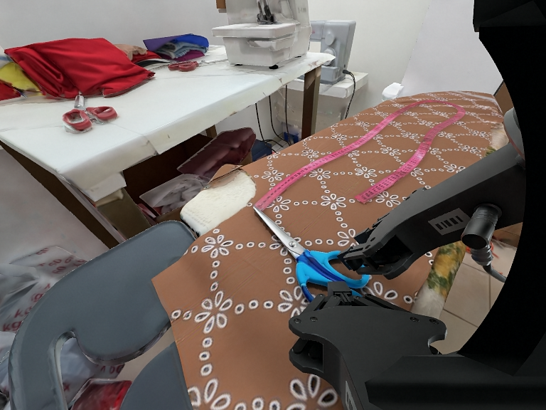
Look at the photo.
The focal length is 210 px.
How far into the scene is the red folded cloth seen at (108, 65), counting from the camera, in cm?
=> 50.7 cm
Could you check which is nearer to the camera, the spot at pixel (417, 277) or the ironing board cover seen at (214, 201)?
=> the spot at pixel (417, 277)
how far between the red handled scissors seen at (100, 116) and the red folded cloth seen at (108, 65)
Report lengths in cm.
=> 23.3 cm
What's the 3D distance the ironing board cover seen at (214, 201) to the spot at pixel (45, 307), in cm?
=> 20.8 cm
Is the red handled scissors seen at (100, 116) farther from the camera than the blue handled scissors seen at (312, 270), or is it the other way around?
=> the red handled scissors
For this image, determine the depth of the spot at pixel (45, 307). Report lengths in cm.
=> 21.7 cm
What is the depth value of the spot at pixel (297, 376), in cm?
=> 16.1 cm
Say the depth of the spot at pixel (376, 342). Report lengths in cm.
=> 10.5 cm
